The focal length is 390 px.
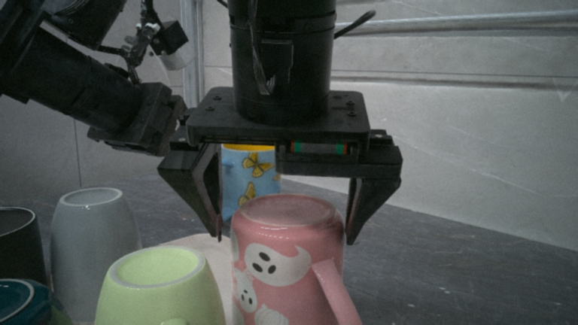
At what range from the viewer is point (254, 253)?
0.872 feet

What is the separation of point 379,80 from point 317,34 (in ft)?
1.72

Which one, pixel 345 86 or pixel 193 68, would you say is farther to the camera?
pixel 193 68

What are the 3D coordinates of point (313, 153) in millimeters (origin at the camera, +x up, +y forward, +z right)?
(5, 217, 13)

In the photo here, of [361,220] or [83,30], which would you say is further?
[83,30]

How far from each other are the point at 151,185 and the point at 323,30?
0.63 m

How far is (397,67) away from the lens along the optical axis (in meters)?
0.67

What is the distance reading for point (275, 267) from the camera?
10.30 inches

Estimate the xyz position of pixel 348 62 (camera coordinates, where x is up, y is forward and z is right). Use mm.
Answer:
(185, 725, 110)

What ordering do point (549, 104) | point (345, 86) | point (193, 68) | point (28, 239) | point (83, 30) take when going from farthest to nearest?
point (193, 68) → point (345, 86) → point (549, 104) → point (83, 30) → point (28, 239)

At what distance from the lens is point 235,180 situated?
0.53 meters

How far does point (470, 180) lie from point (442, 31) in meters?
0.24

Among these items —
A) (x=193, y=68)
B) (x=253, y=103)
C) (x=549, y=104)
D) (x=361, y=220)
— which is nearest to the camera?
(x=253, y=103)

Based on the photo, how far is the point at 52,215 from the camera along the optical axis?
59.8 cm

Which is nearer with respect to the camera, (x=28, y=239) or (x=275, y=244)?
(x=275, y=244)

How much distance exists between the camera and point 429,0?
62.0cm

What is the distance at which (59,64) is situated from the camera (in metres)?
0.33

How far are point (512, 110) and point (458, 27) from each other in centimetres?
14.9

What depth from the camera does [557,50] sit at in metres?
0.53

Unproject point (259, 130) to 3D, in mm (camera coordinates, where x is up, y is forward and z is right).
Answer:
(17, 214, -16)

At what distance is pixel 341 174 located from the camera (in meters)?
0.22

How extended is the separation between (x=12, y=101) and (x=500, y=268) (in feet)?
2.66

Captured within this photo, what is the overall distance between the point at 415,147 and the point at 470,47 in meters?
0.18
